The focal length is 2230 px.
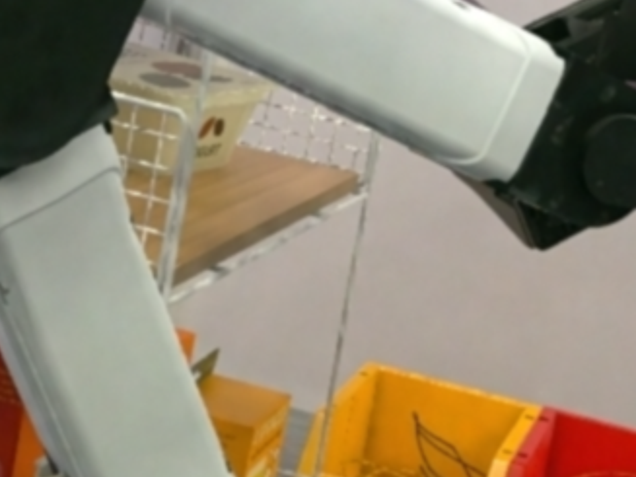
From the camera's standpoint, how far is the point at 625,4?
885mm

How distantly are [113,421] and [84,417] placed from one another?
1.1 centimetres

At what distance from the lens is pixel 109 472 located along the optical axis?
2.535ft

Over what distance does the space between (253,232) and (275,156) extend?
0.168 meters

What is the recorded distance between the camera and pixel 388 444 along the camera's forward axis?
147.1 centimetres

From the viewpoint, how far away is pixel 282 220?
3.455 ft

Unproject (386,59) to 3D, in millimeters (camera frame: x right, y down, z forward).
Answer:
(24, -63, 783)

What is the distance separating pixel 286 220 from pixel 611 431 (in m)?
0.447

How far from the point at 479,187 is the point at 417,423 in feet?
1.330

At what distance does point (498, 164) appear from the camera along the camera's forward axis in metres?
0.813

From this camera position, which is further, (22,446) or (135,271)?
(22,446)

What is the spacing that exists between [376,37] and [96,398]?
15.8cm

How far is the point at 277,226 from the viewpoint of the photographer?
104.6 cm

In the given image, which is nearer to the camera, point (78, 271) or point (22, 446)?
point (78, 271)

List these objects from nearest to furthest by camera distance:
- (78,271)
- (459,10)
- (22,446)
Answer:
(78,271) → (459,10) → (22,446)

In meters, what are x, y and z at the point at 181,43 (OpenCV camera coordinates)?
(-0.098, -0.140, 1.609)

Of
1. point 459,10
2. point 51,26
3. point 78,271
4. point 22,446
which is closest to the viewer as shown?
point 51,26

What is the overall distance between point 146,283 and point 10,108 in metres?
0.095

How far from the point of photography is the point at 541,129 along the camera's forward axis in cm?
81.8

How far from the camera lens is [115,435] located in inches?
30.29

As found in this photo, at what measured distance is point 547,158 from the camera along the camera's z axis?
824 millimetres

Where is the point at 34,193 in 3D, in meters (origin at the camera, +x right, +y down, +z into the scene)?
(-0.091, -0.014, 0.717)
